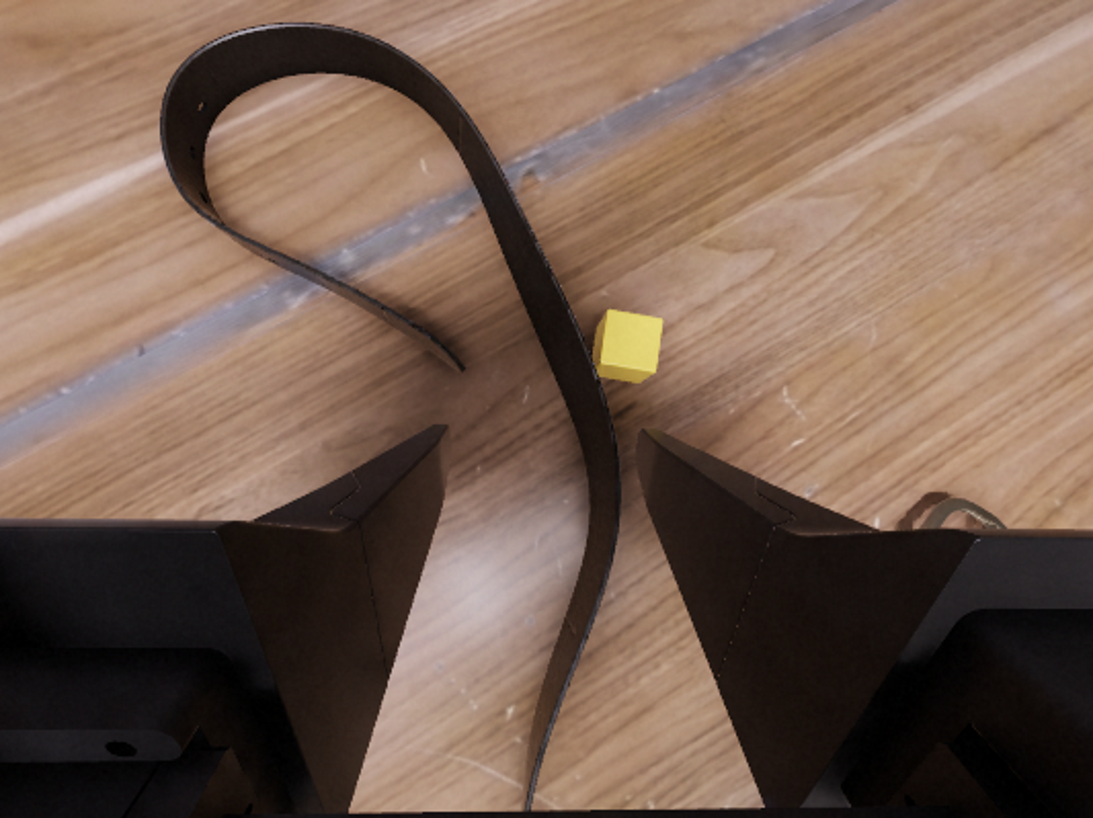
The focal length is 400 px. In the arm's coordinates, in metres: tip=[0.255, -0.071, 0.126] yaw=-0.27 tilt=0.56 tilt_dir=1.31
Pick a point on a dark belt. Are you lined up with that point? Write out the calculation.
Dark belt: pixel (238, 70)
Going straight down, the gripper lands at: (531, 450)
Offset right in the image ≈ -0.153 m
Offset up in the image ≈ 0.190 m
Image right, in the arm's axes = (cos(yaw), sin(yaw)) = (cos(-0.27), sin(-0.27)) = (0.964, -0.267)
Image up, in the arm's axes = (-sin(yaw), cos(yaw)) = (0.267, 0.964)
Move = offset right · image right + offset up · image up = -0.153 · (0.964, -0.267) + 0.190 · (0.267, 0.964) = (-0.097, 0.224) m
New position = tip + move = (0.255, -0.071) + (-0.097, 0.224) = (0.158, 0.153) m
Length of the move = √((-0.097)² + 0.224²) = 0.244 m
Lined up (within 0.02 m)? 0.244 ≥ 0.02, so no
